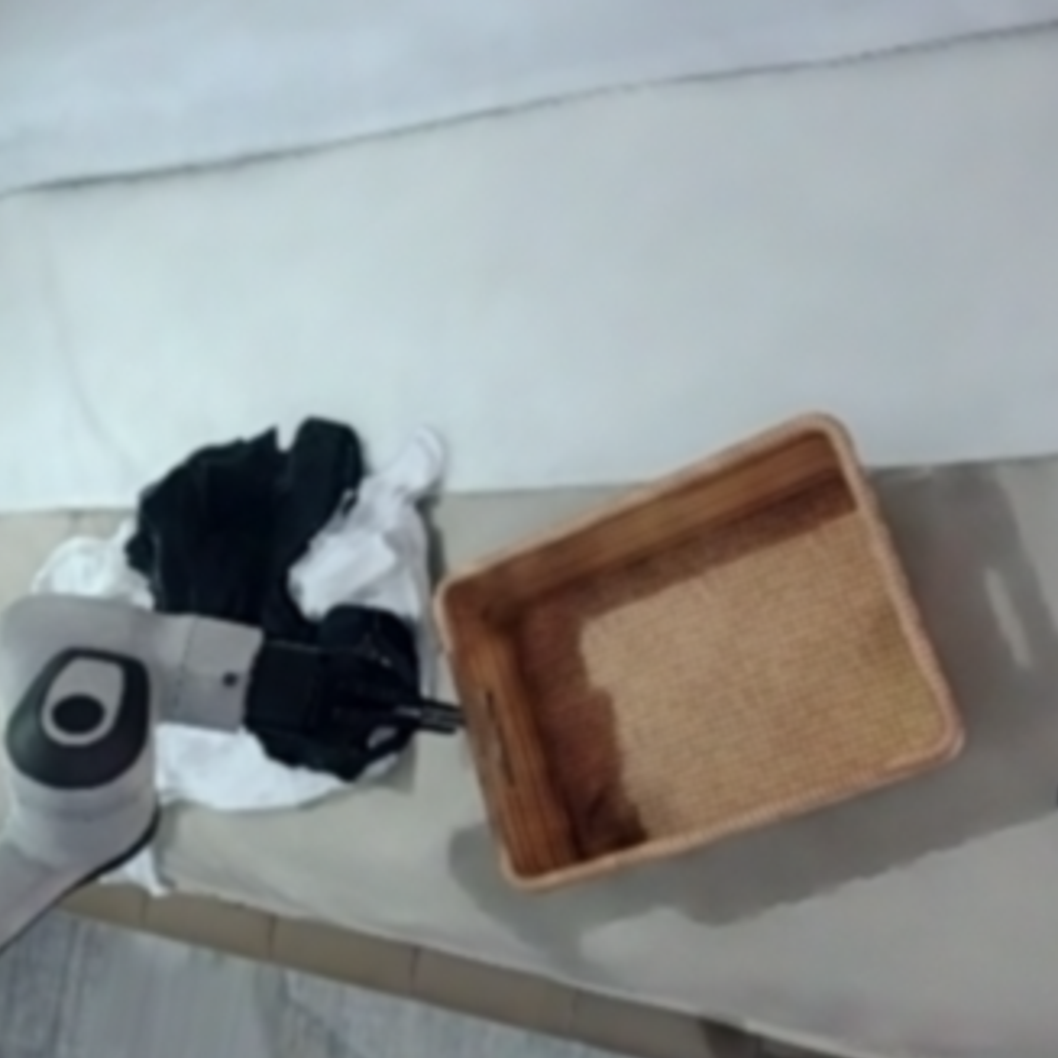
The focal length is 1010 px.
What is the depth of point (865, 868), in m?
0.897
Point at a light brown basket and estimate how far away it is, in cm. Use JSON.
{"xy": [791, 690], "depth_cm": 91.4}
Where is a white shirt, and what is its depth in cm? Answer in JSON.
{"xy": [376, 522], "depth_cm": 107.4}
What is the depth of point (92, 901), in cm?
145.0
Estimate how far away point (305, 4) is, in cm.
120.2
